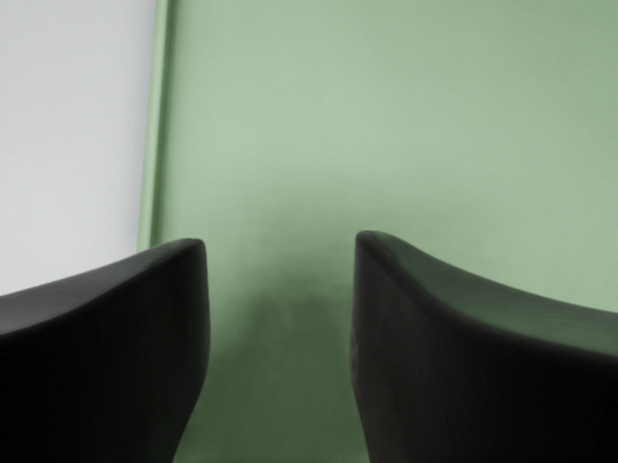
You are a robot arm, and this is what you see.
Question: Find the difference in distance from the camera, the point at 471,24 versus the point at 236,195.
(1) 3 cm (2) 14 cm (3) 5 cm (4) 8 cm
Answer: 3

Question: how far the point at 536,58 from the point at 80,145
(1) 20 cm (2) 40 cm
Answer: 1

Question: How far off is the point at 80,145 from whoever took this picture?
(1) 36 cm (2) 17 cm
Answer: 2

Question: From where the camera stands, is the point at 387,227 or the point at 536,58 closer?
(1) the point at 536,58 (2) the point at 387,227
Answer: 2

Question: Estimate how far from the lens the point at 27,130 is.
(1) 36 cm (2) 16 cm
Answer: 2

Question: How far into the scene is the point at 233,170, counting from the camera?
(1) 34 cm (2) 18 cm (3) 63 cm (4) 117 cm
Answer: 2

